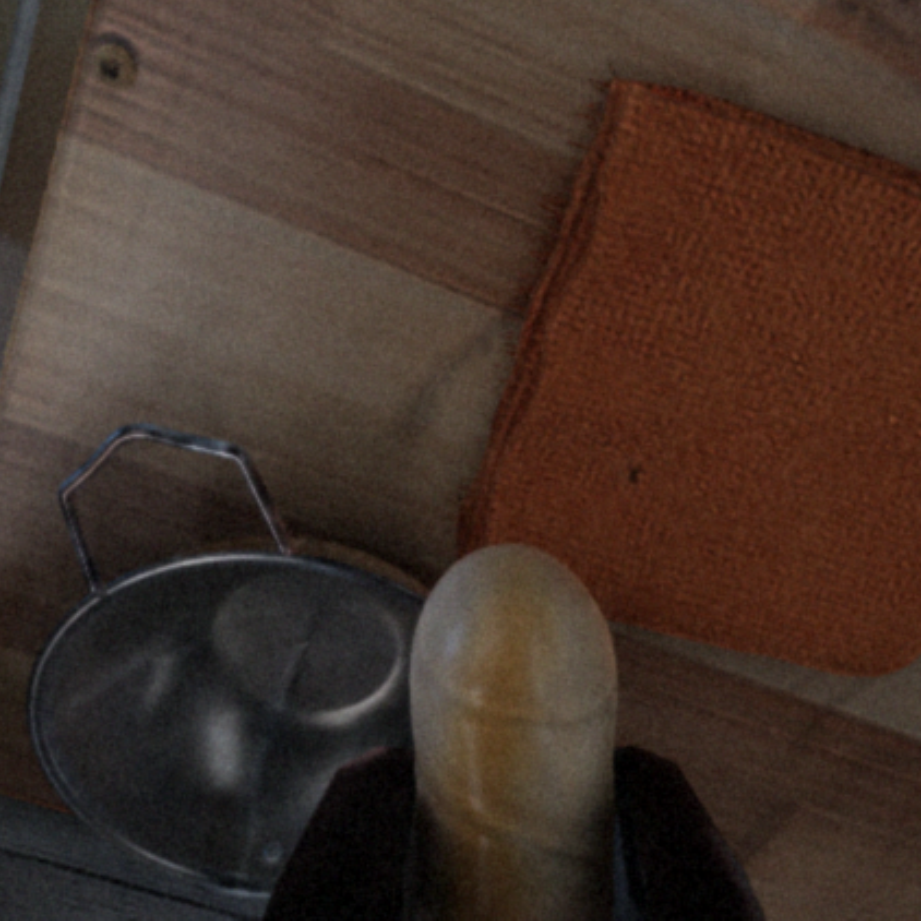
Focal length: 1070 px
**Question:** Are you pointing at the silver metal pan located at (217, 671) closely enough that the miss is under 30 millimetres?
**Answer:** Nope

**Question:** What is the separation between the fingertips and the orange cloth located at (841, 332), in mm? Reply in plain English.
**Answer:** From the fingertips, the distance to the orange cloth located at (841, 332) comes to 97 millimetres.

**Question:** Would the hand remain short of the silver metal pan located at (217, 671) following a 200 millimetres forward move along its axis?
**Answer:** Nope

